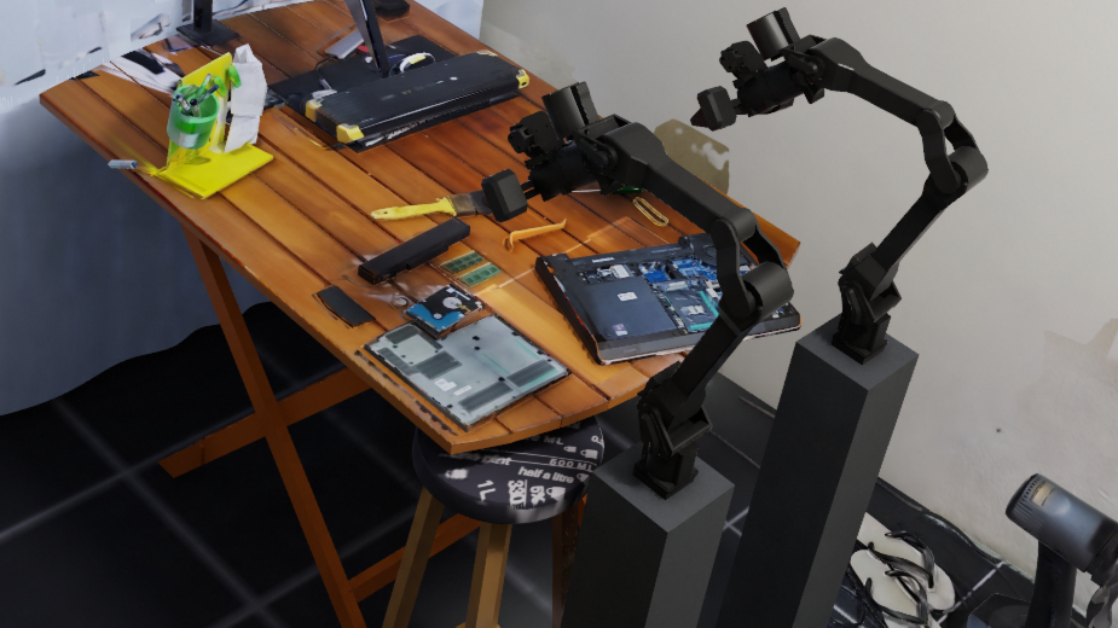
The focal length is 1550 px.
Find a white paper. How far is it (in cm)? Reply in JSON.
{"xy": [255, 85], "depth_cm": 258.5}
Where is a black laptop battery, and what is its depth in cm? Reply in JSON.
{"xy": [384, 269], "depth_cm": 235.2}
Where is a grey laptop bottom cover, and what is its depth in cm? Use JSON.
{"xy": [485, 378], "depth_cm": 220.2}
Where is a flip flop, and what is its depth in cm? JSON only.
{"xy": [911, 606], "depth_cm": 303.3}
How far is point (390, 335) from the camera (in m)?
2.25
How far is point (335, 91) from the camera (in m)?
2.74
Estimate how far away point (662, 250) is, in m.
2.53
